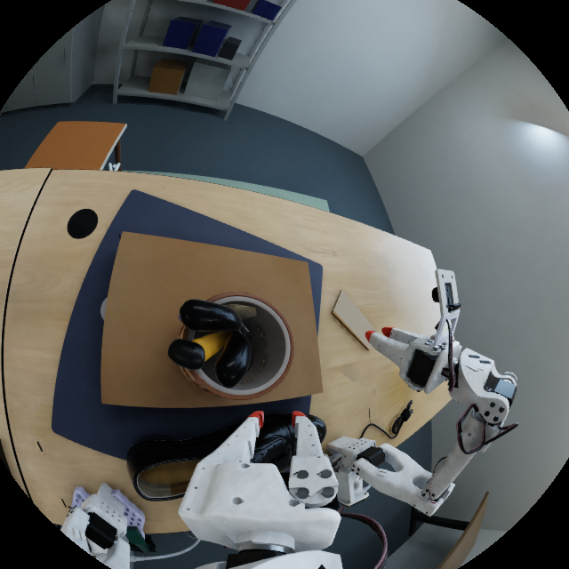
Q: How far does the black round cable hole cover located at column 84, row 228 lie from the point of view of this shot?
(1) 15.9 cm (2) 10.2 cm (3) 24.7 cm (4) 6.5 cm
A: 3
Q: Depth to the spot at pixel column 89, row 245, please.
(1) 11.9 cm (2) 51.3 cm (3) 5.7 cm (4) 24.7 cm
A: 4
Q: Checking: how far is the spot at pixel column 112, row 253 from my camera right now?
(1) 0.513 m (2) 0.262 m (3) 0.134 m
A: 2
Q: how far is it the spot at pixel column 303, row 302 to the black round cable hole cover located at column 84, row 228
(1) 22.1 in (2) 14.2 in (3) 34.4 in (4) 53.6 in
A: 2
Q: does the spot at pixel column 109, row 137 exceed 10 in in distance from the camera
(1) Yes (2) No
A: 1
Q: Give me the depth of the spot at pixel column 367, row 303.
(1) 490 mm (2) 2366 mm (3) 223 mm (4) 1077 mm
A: 1
